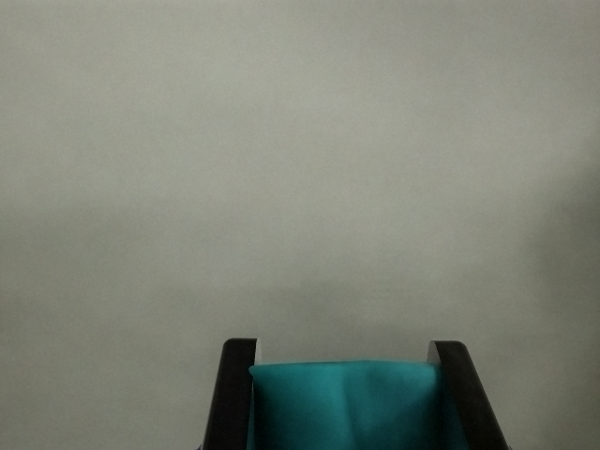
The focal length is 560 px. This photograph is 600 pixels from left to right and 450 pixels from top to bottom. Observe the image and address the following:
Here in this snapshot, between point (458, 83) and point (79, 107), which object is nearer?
point (79, 107)

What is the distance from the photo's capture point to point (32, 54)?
6.21 inches

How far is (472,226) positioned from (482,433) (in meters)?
0.104

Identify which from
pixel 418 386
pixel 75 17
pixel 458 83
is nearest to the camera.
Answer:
pixel 418 386

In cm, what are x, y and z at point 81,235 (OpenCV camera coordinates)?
(-6.3, 0.3, 16.2)

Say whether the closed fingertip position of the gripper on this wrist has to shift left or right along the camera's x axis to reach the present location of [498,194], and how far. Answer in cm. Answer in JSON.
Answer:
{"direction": "right", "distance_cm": 5.7}

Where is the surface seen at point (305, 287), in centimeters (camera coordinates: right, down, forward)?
(0.2, 2.0, 17.5)

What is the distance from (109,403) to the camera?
16.5cm

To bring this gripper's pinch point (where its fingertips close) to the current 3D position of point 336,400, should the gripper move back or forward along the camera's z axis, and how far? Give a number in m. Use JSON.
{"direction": "back", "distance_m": 0.019}

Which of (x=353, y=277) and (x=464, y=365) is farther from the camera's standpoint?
(x=353, y=277)

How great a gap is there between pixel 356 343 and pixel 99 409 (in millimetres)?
80

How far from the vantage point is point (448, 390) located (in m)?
0.100

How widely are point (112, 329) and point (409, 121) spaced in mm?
112

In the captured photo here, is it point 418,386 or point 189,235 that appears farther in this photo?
point 189,235

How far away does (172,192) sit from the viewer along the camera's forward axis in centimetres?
16.6

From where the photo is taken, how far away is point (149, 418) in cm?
16.7

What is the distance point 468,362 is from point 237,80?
0.107 metres

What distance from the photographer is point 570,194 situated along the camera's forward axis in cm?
19.1

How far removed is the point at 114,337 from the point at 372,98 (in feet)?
0.352

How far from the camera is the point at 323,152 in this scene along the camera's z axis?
6.87 inches

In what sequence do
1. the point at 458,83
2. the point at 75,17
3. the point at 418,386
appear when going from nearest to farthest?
the point at 418,386
the point at 75,17
the point at 458,83

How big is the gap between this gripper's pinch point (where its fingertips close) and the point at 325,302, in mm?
58

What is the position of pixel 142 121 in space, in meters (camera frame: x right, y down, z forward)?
(-0.046, -0.030, 0.164)

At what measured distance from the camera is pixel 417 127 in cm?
18.0

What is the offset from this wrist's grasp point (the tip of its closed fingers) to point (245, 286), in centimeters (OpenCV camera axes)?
(-2.6, -1.2, 5.3)

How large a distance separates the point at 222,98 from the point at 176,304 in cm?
6.3

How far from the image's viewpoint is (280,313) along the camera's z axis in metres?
0.174
